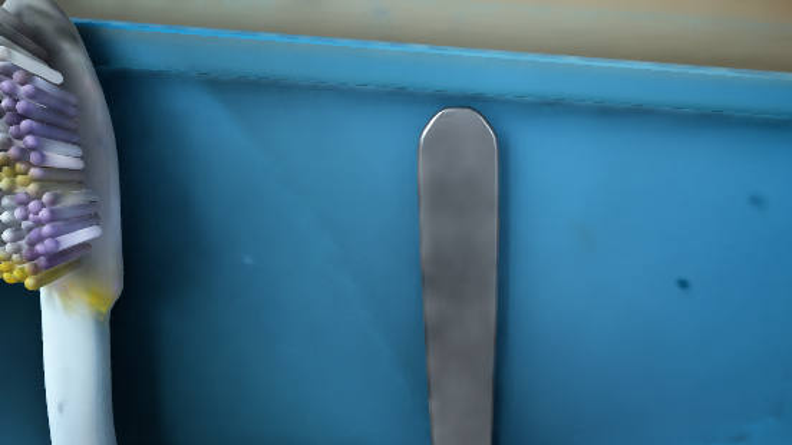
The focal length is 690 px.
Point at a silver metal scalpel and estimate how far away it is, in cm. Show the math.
Location: (469, 343)
Opposite edges: (423, 311), (497, 311)
Span in pixels = 497 − 423 = 74 px
Actual span ≈ 1.1 cm
Distance = focal length × actual span / span in pixels = 690 × 1.1 / 74 = 10.3 cm
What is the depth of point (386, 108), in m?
0.090
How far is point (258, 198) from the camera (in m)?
0.095
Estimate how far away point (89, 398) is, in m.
0.096
